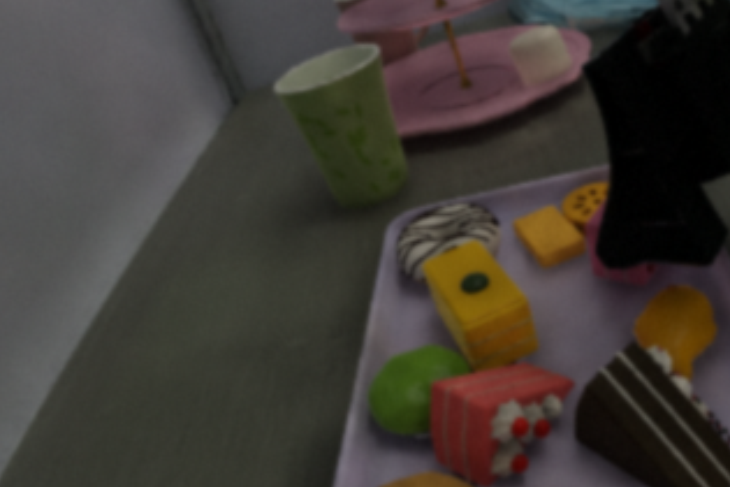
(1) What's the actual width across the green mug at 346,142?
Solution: I'd say 0.070 meters.
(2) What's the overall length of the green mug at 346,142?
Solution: I'd put the green mug at 346,142 at 0.132 meters.
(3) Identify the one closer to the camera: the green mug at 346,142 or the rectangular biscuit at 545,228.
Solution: The rectangular biscuit is closer.
